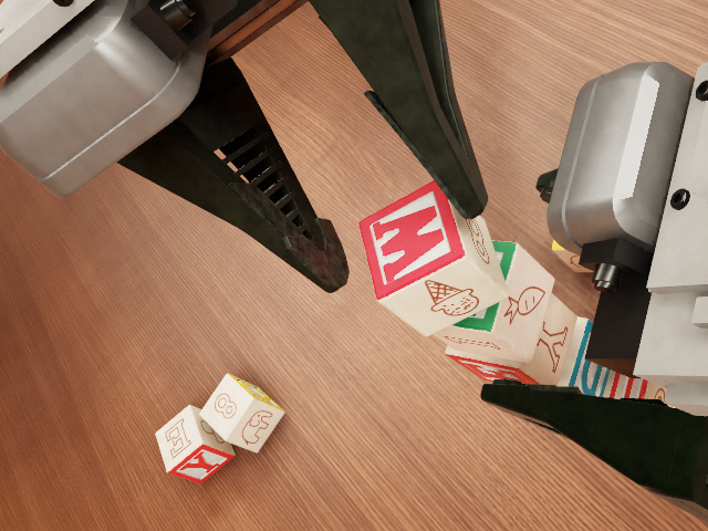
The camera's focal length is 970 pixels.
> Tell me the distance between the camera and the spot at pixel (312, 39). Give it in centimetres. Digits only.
70
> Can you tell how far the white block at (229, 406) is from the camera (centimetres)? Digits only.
56
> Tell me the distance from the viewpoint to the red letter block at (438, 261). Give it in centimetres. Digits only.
27
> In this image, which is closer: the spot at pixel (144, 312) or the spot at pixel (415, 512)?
spot at pixel (415, 512)
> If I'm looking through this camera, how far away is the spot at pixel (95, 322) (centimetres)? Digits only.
71
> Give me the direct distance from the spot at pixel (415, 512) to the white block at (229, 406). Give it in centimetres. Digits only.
13
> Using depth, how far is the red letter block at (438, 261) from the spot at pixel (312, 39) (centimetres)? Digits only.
46
